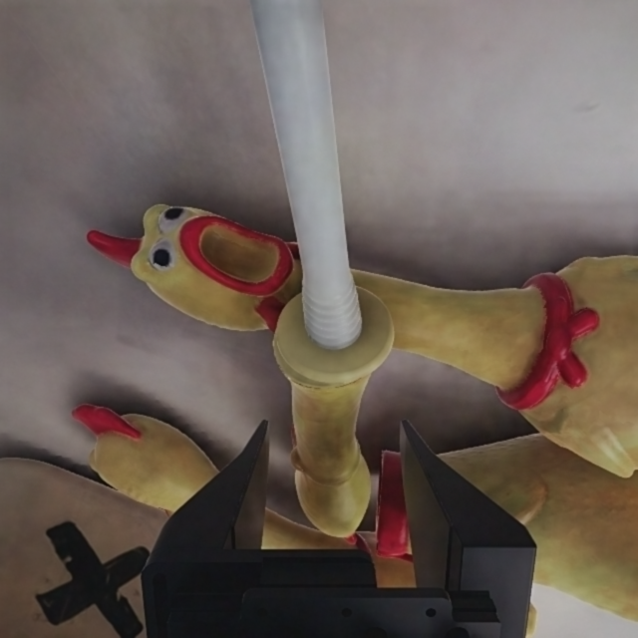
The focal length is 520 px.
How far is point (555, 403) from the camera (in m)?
0.174
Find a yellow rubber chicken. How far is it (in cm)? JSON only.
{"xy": [129, 456], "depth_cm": 23.2}
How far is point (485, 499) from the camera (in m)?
0.160
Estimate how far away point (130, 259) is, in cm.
18.2
